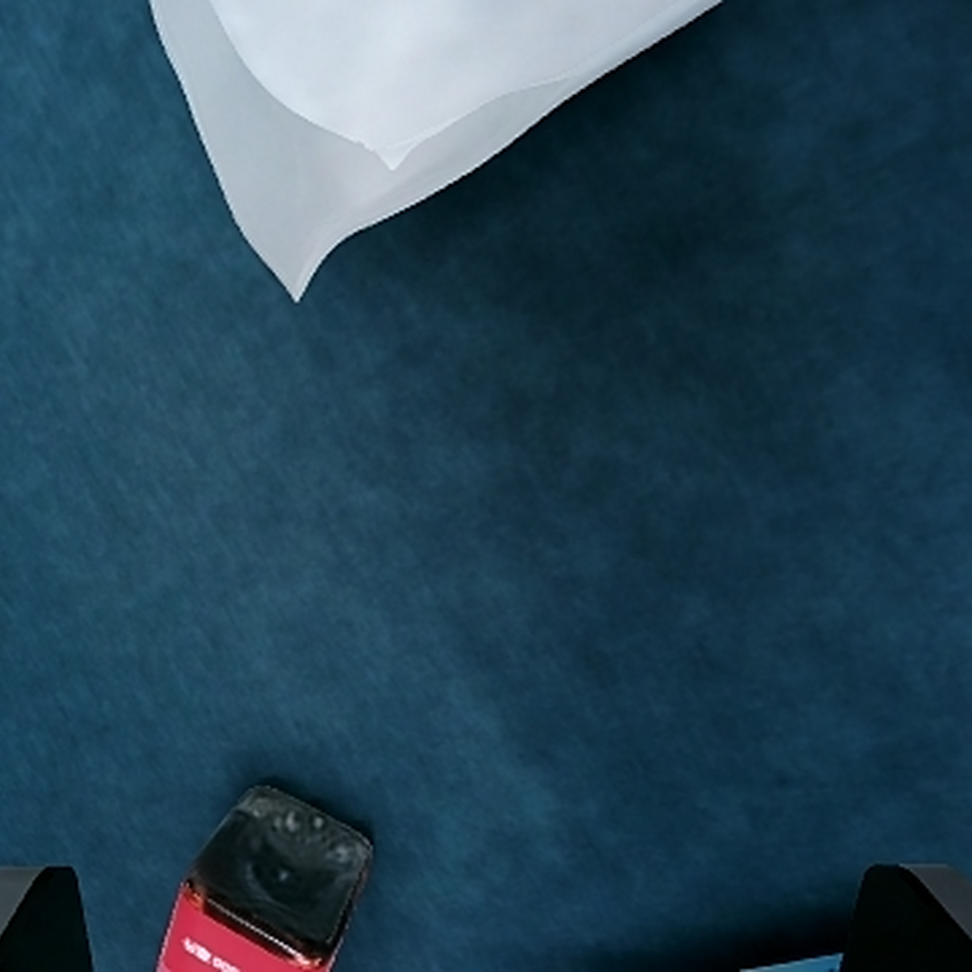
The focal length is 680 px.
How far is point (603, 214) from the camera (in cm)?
19.2
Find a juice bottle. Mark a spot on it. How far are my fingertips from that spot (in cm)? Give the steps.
Where the fingertips would meet: at (463, 880), depth: about 8.0 cm
Juice bottle: at (244, 903), depth: about 22.0 cm
Forward = object depth - fingertip depth = 22.0 - 8.0 = 14.0 cm
Right of the fingertips: about -5.8 cm
Down from the fingertips: about 8.9 cm
Straight-line distance = sqrt(forward^2 + right^2 + down^2) = sqrt(14.0^2 + (-5.8)^2 + 8.9^2) = 17.6 cm
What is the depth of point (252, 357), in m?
0.233
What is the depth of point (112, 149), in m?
0.230
